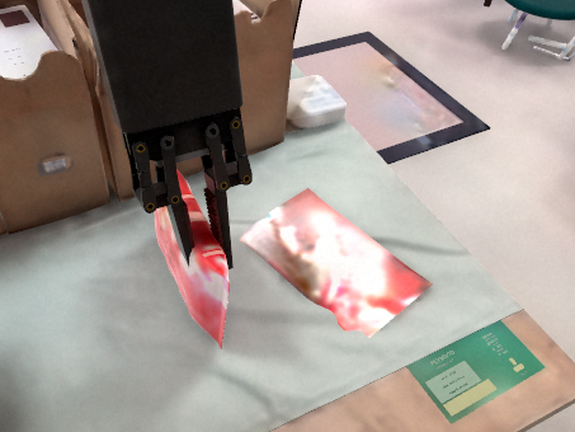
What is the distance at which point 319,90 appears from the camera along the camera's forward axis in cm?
77.5

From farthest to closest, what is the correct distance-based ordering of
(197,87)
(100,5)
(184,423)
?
(184,423) > (197,87) > (100,5)

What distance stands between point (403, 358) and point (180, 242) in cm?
23.2

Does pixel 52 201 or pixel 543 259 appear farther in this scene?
pixel 543 259

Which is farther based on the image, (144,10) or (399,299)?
(399,299)

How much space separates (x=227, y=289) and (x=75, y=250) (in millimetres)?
221

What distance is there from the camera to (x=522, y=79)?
1.882m

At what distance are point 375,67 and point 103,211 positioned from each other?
55.62 inches

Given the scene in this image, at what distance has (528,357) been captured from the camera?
53.3 centimetres

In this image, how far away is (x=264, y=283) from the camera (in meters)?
0.566

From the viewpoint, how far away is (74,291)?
54.2 centimetres

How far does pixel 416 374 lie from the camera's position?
511 mm

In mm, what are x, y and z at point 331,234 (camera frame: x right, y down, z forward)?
(48, 20, 611)

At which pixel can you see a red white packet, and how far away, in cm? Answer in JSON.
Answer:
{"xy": [305, 231], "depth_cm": 61.1}

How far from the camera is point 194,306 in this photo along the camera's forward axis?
1.595 ft

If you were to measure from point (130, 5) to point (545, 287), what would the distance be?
117.4 cm

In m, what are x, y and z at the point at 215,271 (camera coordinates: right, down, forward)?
(-0.057, 0.043, 0.440)

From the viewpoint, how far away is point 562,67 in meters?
1.953
